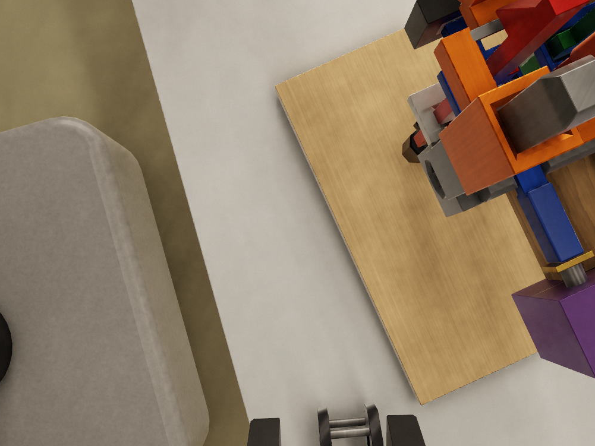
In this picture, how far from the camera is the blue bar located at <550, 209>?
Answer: 205 millimeters
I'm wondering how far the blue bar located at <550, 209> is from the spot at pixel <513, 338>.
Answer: 150 millimeters
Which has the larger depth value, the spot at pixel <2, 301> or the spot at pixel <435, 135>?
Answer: the spot at pixel <2, 301>
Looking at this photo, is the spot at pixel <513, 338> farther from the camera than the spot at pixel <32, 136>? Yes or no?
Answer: no
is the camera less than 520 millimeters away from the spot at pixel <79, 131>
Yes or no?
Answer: no
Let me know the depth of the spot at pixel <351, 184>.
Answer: 344 millimeters
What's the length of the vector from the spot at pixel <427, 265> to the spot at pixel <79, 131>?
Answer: 615 millimeters
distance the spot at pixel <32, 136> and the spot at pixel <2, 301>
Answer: 199 millimeters
